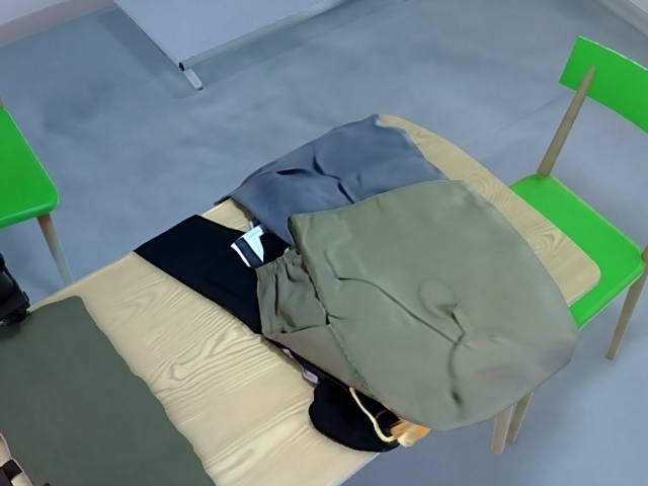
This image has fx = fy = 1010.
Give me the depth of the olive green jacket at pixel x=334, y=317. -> roughly 172 cm
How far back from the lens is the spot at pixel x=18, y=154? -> roughly 242 cm
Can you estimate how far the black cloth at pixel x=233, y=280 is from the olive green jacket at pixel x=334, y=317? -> roughly 24 cm
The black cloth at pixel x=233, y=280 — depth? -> roughly 187 cm
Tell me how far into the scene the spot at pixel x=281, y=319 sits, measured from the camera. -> roughly 179 cm
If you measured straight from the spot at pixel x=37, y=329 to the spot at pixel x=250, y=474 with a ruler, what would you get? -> roughly 46 cm
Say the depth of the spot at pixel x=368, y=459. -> roughly 168 cm
